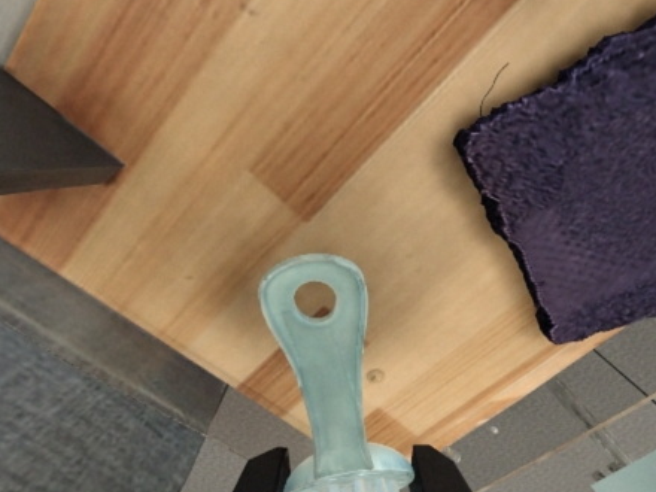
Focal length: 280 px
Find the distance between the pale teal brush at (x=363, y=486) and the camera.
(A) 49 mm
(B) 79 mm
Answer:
B
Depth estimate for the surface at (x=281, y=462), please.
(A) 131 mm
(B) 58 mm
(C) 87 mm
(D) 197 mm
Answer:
C
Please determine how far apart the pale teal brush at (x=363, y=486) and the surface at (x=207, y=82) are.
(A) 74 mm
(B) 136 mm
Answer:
B
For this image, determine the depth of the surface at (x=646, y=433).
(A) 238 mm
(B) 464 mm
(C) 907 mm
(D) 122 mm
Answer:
C
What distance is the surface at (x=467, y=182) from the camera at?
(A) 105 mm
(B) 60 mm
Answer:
A
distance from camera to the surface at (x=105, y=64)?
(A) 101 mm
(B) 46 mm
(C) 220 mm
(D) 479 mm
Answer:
A
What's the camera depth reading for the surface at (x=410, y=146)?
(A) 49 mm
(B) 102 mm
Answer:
B
